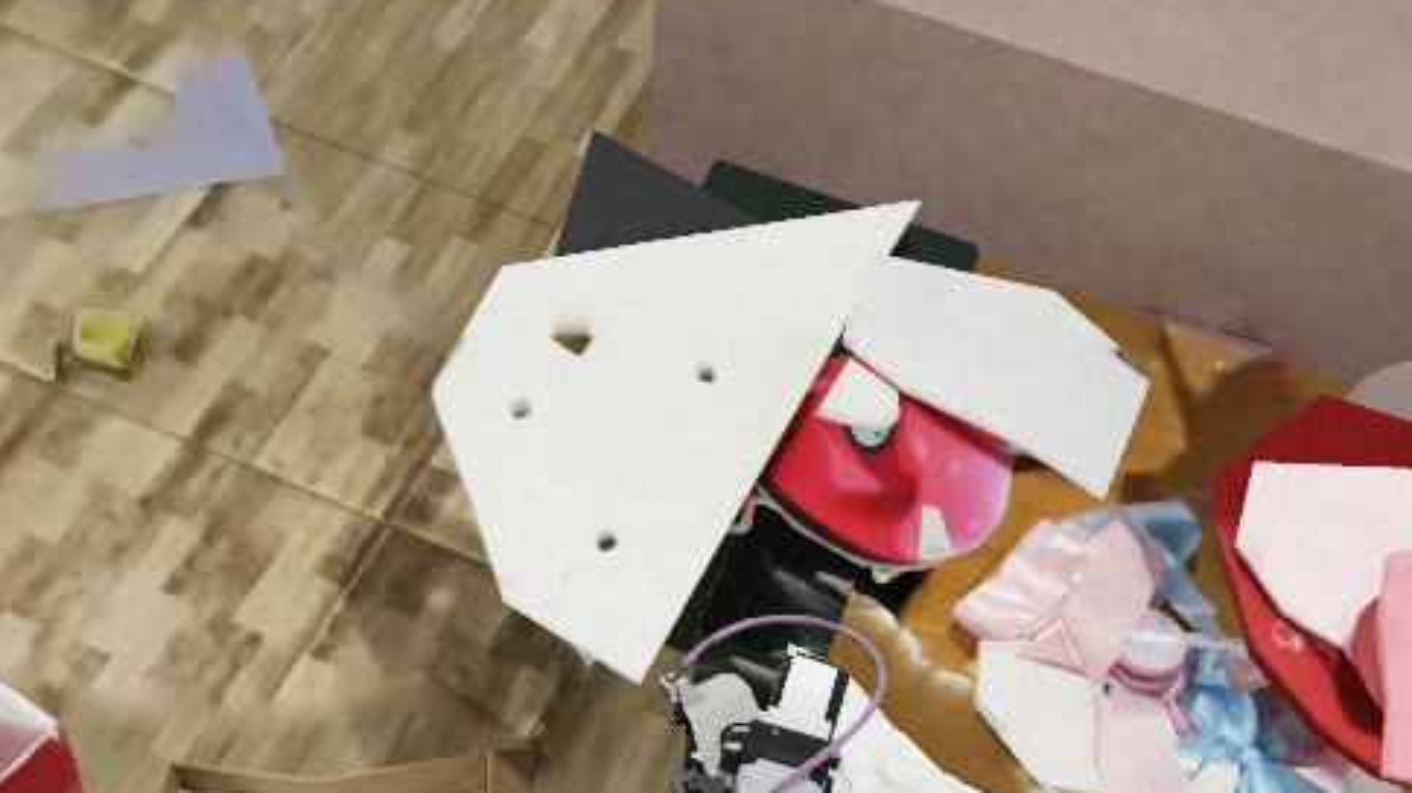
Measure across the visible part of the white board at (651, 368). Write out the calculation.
Physical size: about 30.9 cm
Endpoints: (496, 279), (777, 442)
Apparent size = sqrt((777 - 496)^2 + (442 - 279)^2) = 325 px
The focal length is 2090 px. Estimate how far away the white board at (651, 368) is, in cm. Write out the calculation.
Distance = focal length * physical size / apparent size = 2090 * 30.9 / 325 = 198.7 cm
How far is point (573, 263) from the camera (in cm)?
201.7
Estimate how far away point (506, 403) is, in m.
1.92
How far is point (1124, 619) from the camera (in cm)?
197.5
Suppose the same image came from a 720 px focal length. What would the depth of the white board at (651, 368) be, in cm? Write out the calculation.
Distance = focal length * physical size / apparent size = 720 * 30.9 / 325 = 68.5 cm
